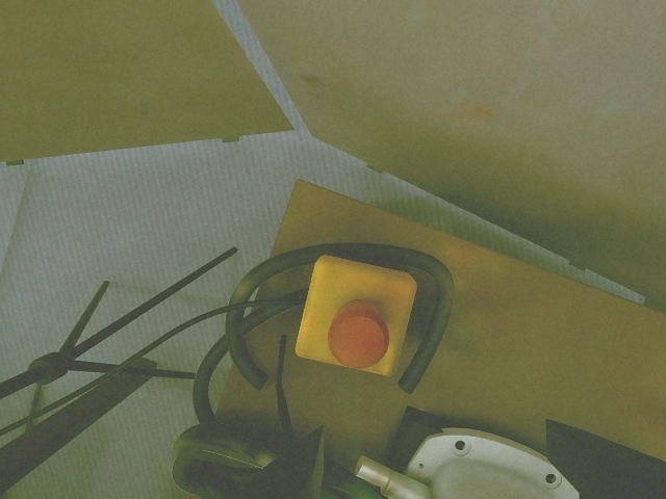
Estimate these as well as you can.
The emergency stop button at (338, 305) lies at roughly 25 centimeters from the camera.
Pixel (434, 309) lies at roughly 31 centimeters from the camera.
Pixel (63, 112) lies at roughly 61 centimeters from the camera.
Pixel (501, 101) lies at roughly 27 centimeters from the camera.
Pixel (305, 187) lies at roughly 31 centimeters from the camera.
